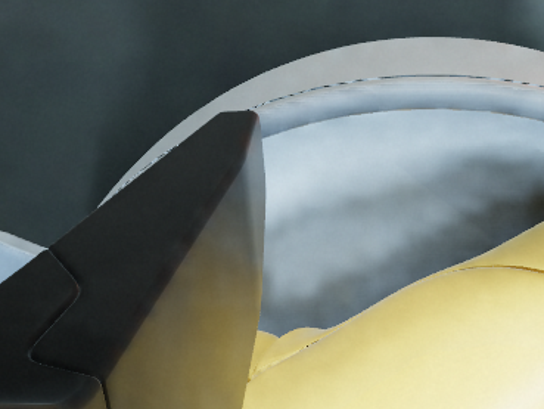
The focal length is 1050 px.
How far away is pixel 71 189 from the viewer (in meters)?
0.199

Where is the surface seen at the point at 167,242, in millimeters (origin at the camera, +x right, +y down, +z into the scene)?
(-8, 3, 79)

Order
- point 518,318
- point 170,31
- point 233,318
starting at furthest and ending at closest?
point 170,31 → point 518,318 → point 233,318

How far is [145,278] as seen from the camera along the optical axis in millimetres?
73

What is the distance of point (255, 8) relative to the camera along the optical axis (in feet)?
0.584

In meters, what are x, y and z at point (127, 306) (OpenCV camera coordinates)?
(-0.009, 0.007, 0.070)

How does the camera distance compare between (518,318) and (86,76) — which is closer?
(518,318)

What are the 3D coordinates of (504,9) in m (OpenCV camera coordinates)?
(0.039, -0.033, 0.173)

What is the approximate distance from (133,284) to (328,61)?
72 mm

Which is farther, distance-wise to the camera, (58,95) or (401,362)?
(58,95)

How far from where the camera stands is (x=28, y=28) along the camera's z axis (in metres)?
0.185

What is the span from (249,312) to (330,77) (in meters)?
0.041

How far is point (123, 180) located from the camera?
0.464ft

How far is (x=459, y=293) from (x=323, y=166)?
1.48 inches

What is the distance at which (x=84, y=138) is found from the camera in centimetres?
19.4

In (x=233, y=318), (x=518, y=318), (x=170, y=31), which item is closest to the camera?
(x=233, y=318)

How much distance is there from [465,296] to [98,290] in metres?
0.096

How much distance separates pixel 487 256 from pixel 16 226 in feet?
0.300

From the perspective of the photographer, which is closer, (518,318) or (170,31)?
(518,318)

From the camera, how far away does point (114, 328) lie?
0.220 ft

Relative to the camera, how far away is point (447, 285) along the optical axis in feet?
0.532

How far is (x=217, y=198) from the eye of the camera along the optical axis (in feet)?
0.284
